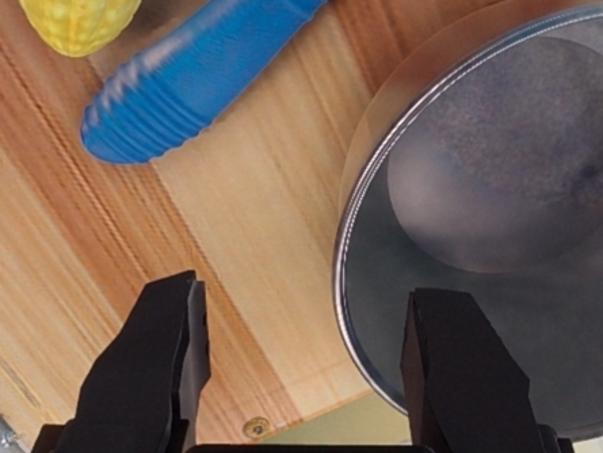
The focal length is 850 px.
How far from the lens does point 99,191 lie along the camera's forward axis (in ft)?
0.72

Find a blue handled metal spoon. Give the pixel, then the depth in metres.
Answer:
[151, 103], 0.193 metres

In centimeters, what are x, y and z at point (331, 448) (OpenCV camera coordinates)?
(0.3, 2.4, 9.4)

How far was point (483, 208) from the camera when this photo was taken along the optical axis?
23.6 centimetres

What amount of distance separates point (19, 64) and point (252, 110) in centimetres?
5.7

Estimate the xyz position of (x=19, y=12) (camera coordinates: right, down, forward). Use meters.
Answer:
(-0.065, -0.049, 0.193)

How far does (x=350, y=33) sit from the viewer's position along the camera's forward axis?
0.21 metres

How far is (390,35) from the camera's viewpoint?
207mm

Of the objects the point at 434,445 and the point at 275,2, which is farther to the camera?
the point at 275,2

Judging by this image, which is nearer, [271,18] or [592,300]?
[271,18]

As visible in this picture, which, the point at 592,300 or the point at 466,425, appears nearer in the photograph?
the point at 466,425

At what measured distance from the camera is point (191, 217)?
0.23 meters

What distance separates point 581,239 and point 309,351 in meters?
0.09

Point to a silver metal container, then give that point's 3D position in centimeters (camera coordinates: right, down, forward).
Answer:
(576, 133), at (7.5, -2.5, 22.7)

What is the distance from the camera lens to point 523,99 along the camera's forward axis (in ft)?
0.72

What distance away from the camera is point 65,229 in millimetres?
224

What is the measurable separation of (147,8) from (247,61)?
1.14 inches

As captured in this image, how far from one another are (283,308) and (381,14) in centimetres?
9.0

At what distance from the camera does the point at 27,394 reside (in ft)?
0.82
